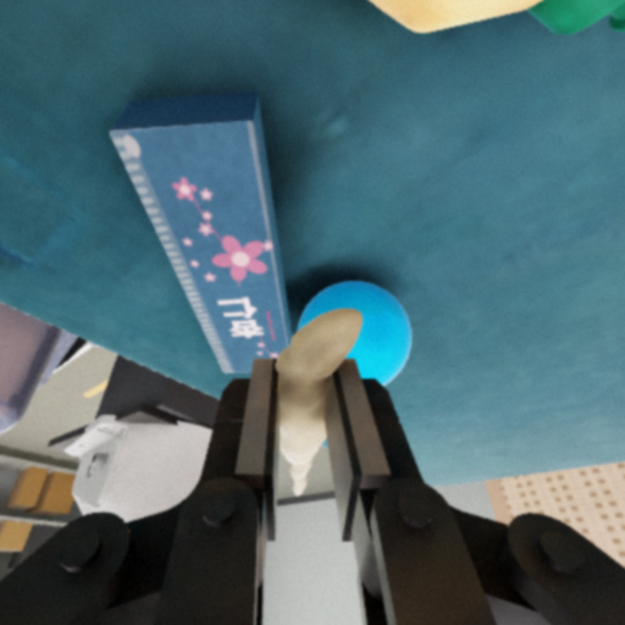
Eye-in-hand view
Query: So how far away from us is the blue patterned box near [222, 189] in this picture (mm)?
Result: 132 millimeters
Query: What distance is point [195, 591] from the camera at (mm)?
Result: 40 millimeters
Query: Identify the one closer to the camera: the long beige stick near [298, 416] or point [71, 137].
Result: the long beige stick near [298, 416]
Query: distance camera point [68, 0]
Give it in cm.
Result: 11.0 centimeters
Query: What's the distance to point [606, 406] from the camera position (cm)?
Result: 35.6 centimeters
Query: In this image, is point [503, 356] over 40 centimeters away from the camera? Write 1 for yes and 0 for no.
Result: 0
